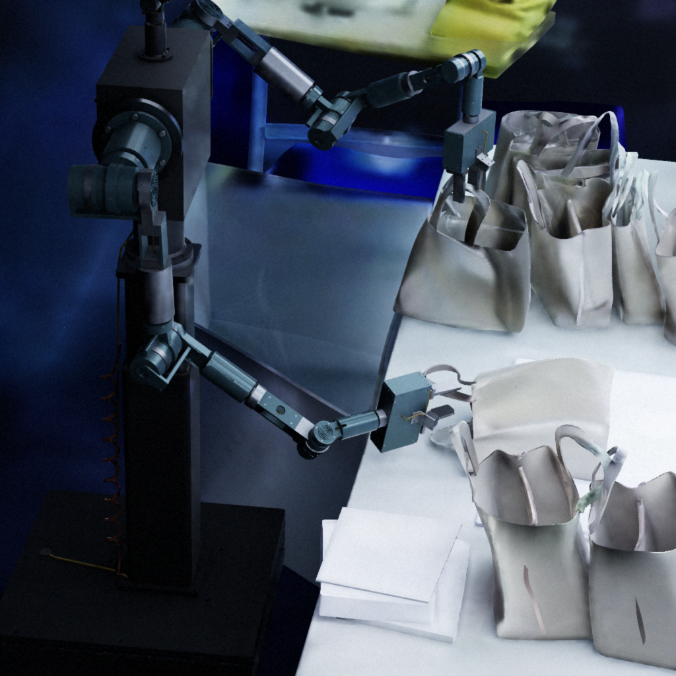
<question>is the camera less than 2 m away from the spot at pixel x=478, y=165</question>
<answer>no</answer>
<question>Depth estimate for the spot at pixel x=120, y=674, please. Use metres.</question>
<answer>4.08 m</answer>
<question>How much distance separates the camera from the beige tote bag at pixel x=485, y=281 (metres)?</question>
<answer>4.17 m</answer>
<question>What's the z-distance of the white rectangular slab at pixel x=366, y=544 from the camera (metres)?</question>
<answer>3.45 m</answer>
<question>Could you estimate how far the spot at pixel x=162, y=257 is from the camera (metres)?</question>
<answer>3.45 m</answer>
